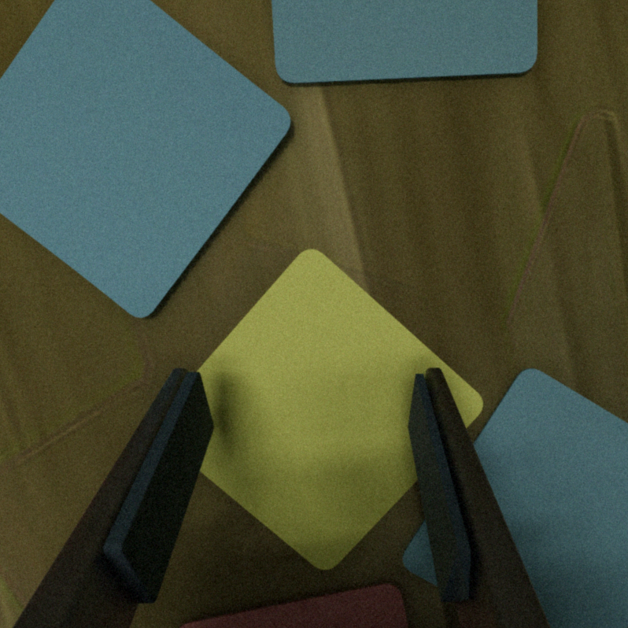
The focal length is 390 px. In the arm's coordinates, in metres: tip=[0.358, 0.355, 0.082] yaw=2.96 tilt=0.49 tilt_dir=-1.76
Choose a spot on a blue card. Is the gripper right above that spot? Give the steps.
Blue card: at (147, 129)
Going straight down, the gripper lands at: (312, 382)
Offset right in the picture ≈ -0.049 m
Offset up in the picture ≈ 0.077 m
Picture right, in the arm's axes = (cos(yaw), sin(yaw)) = (cos(2.96), sin(2.96)) = (-0.984, 0.181)
Picture up, in the arm's axes = (-sin(yaw), cos(yaw)) = (-0.181, -0.984)
Move = offset right × picture right + offset up × picture up = -0.049 × (-0.984, 0.181) + 0.077 × (-0.181, -0.984) = (0.034, -0.085) m
New position = tip + move = (0.358, 0.355) + (0.034, -0.085) = (0.392, 0.270) m
Distance to move = √(0.034² + (-0.085)²) = 0.092 m
Lined up (within 0.02 m)? 0.092 ≥ 0.02, so no
